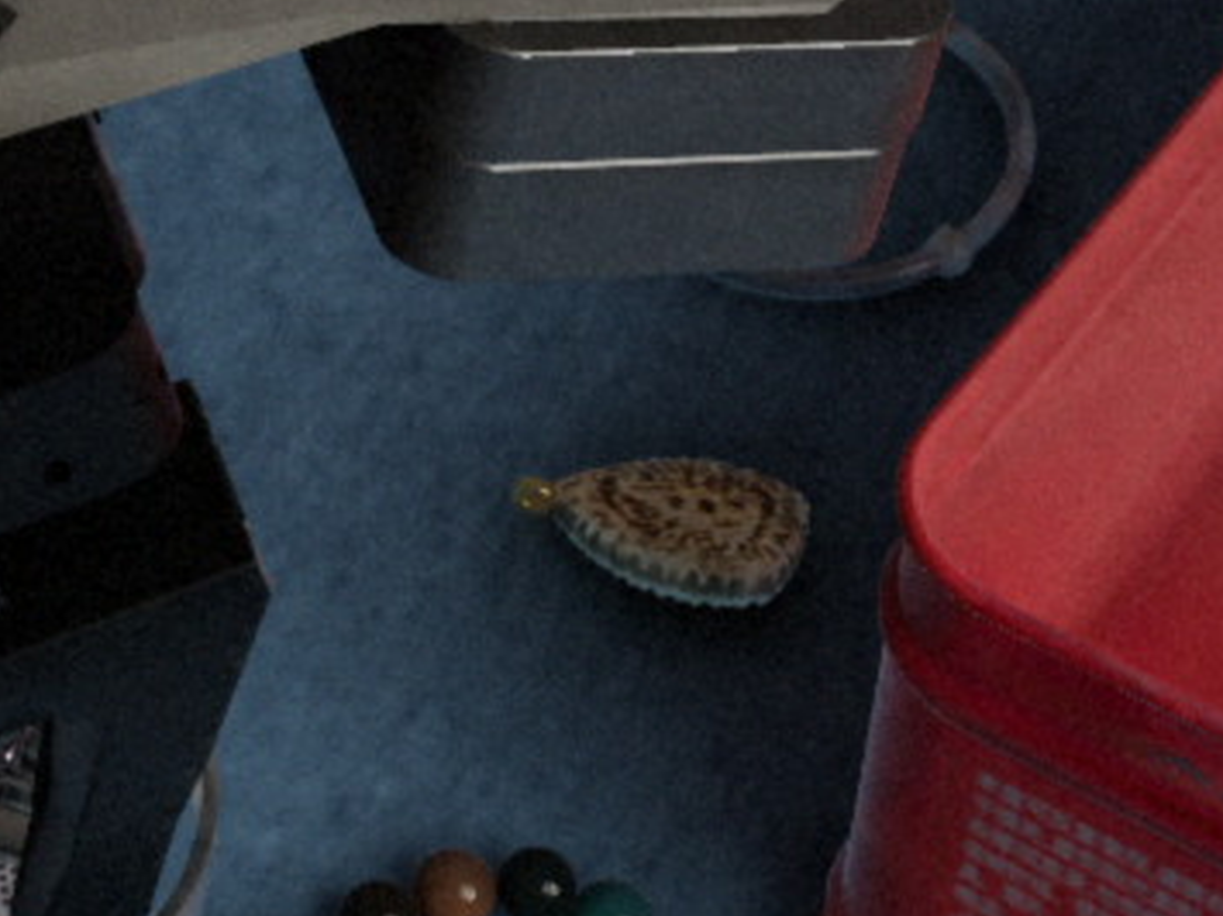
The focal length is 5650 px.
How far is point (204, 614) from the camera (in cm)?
41.7
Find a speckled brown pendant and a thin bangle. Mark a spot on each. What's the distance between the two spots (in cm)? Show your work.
Speckled brown pendant: at (749, 535), depth ≈ 57.5 cm
Thin bangle: at (952, 256), depth ≈ 60.7 cm
Difference across the image ≈ 4.0 cm
Depth difference = 60.7 − 57.5 = 3.2 cm
Total distance = √(difference across the image² + depth difference²) = √(4.0² + 3.2²) = 5.1 cm
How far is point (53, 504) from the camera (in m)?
0.403
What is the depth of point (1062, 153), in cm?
62.4
